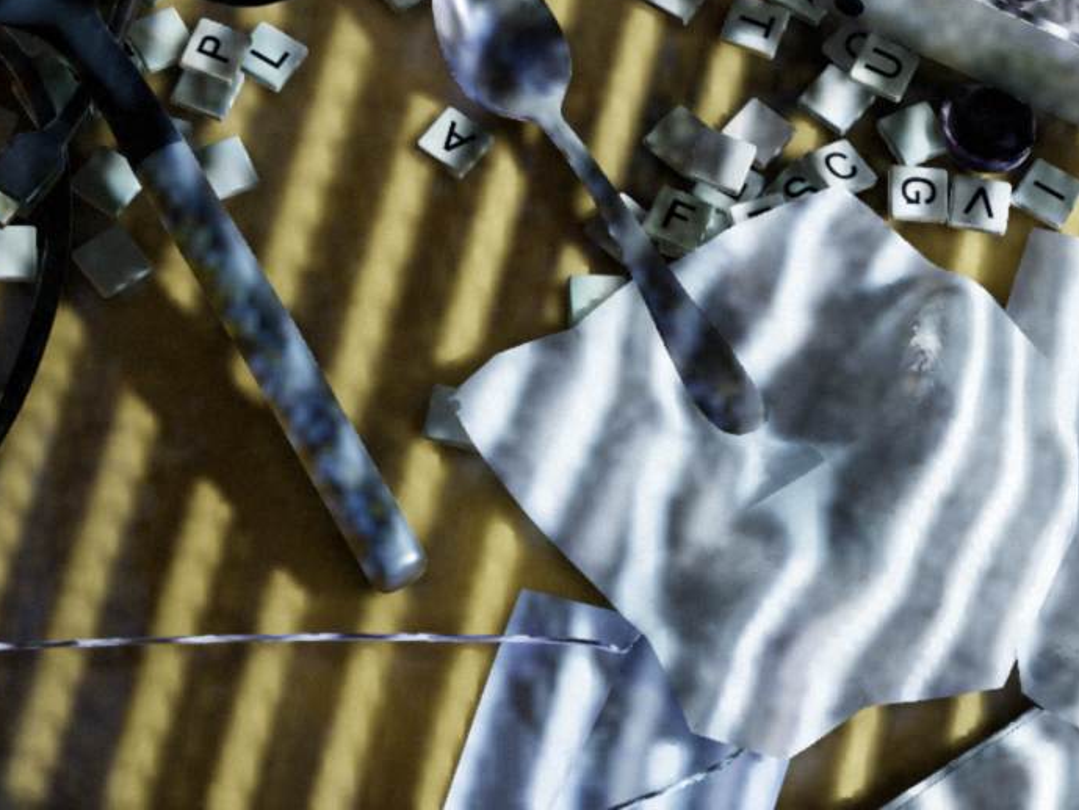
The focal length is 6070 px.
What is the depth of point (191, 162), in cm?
188.7
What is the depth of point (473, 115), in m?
1.949
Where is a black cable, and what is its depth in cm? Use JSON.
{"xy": [11, 174], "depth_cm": 189.3}
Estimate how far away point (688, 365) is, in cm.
190.4
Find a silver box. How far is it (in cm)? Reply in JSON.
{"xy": [992, 52], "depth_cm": 195.3}
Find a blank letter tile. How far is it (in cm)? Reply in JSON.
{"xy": [725, 154], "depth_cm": 194.1}
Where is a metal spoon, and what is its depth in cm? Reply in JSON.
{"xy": [509, 61], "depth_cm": 195.9}
